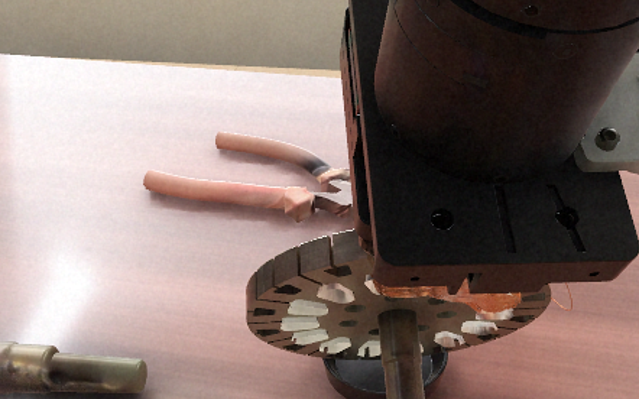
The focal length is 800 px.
Which is closer to where the photo was taken from, the pliers at (328, 201) or pixel (438, 9)? Format: JSON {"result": "pixel (438, 9)"}
Depth-wise, how much farther is pixel (567, 204) than pixel (508, 5)? Use centimetres. Format: JSON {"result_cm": 5.0}
what depth is pixel (349, 213) at
Use centimetres. Format: JSON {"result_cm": 51.6}
What's the z-distance of pixel (476, 126) from the camera? Use centimetres. Format: JSON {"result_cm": 18.0}
Estimate the distance from the camera to pixel (459, 217). Use centimetres. Format: JSON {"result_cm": 19.4}
Give me the range from the camera to pixel (421, 266). Use centimetres. Format: JSON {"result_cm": 18.7}
